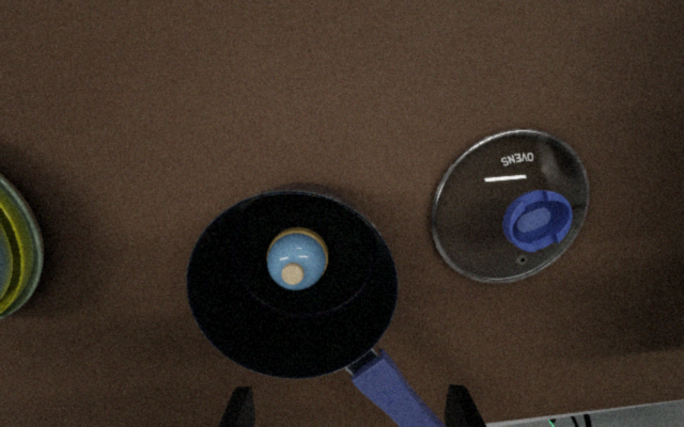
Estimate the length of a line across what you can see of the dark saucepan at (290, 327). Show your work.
True size: about 16.2 cm
Endpoints: (218, 350), (398, 294)
Apparent size = sqrt((398 - 218)^2 + (350 - 294)^2) = 189 px
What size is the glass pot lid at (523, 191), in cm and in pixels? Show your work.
True size: about 17.0 cm
Endpoints: (450, 265), (569, 146)
Apparent size = sqrt((569 - 450)^2 + (265 - 146)^2) = 168 px
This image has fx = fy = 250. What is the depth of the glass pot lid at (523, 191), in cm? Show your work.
Distance from the camera = focal length * true size / apparent size = 250 * 17.0 / 168 = 25.3 cm
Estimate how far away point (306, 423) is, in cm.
34.4
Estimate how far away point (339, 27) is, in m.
0.23
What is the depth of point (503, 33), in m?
0.23
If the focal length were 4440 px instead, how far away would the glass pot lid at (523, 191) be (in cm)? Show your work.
Distance from the camera = focal length * true size / apparent size = 4440 * 17.0 / 168 = 449.3 cm
